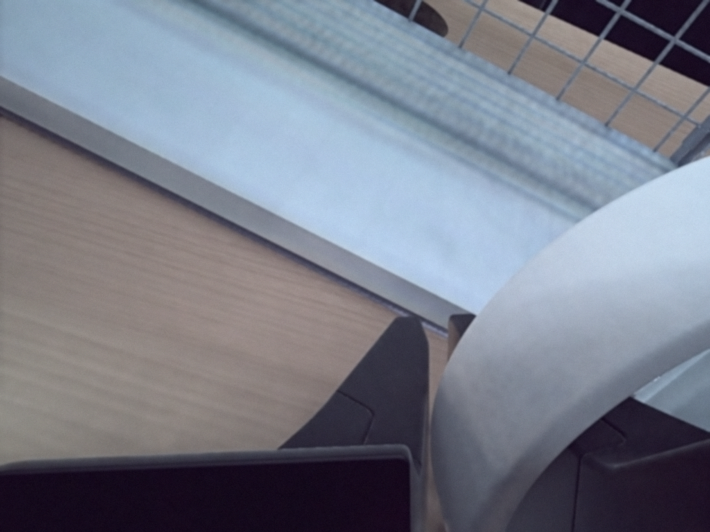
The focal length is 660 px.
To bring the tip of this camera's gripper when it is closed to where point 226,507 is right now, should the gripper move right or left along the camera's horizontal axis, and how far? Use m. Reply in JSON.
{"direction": "left", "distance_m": 0.020}

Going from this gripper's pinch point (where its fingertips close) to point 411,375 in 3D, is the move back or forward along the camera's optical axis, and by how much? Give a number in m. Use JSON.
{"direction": "back", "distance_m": 0.031}

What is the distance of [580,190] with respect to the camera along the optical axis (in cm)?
25.0

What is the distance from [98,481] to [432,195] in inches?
7.21

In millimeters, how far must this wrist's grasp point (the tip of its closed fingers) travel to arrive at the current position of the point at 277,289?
78

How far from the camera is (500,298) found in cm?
7.1

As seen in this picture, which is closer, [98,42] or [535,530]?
[535,530]

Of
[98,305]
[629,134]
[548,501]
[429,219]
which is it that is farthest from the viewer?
[629,134]

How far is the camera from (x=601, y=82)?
37.6cm

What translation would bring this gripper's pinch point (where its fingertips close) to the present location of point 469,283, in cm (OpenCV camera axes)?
(2.0, -0.8, 7.9)

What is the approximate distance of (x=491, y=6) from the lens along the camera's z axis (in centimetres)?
39.0

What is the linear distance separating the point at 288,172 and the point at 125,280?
0.184ft

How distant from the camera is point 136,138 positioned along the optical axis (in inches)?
7.02

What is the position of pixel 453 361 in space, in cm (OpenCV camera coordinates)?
(1.1, 1.1, 7.6)

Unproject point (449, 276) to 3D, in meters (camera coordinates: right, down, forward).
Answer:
(0.027, 0.003, 0.190)

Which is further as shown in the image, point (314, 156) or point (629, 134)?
point (629, 134)

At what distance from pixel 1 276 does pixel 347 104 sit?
0.124 m

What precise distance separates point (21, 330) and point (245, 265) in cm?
5.9

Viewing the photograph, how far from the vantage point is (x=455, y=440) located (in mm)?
71

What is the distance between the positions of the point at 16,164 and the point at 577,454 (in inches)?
6.57

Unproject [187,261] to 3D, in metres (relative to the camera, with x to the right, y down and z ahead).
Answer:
(-0.045, -0.001, 0.177)

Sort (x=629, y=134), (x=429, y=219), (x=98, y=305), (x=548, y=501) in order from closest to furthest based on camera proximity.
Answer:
(x=548, y=501) → (x=98, y=305) → (x=429, y=219) → (x=629, y=134)

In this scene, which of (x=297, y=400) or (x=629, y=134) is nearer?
(x=297, y=400)

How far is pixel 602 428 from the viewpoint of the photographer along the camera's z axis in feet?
0.213

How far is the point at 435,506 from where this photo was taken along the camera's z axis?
0.156 meters

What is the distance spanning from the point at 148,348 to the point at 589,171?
0.187 m

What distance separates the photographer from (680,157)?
297 millimetres
